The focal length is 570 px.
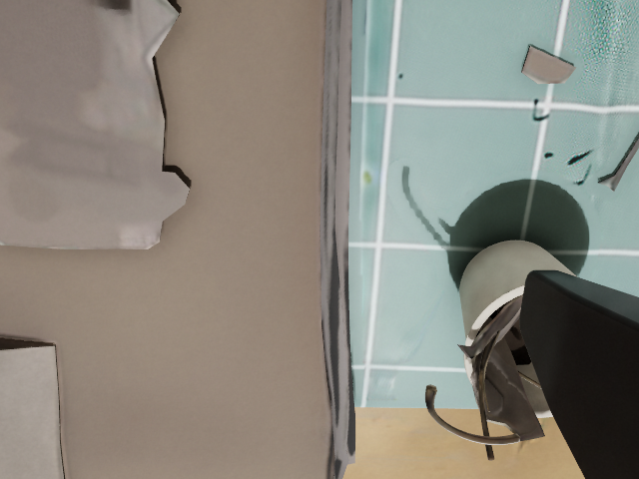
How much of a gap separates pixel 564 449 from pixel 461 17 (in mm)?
1224

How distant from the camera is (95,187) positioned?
184mm

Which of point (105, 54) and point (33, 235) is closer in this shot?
point (105, 54)

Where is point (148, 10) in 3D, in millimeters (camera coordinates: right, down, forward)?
(-50, -67, 165)

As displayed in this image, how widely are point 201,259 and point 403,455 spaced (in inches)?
44.05

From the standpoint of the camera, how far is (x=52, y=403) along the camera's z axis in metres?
0.219

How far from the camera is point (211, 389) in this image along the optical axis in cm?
21.7

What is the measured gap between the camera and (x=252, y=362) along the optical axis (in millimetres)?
213

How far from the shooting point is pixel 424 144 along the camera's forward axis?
0.209 m

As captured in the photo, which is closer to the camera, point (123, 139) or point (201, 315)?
point (123, 139)

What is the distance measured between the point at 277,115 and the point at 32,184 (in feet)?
0.272

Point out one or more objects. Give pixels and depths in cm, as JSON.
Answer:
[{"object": "grey scraps", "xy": [494, 392], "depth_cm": 19.5}, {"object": "small pinkish-brown offcut", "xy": [541, 70], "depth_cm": 19.9}, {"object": "thin pinkish-brown scrap strip", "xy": [613, 185], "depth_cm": 21.5}]

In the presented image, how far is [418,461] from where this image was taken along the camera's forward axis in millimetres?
1208

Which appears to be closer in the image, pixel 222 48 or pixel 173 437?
pixel 222 48

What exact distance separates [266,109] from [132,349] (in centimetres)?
10.3

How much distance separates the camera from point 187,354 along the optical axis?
0.694 feet

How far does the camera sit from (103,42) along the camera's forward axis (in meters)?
0.167

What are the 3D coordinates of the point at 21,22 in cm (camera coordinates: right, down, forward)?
(-8.8, -6.4, 16.5)
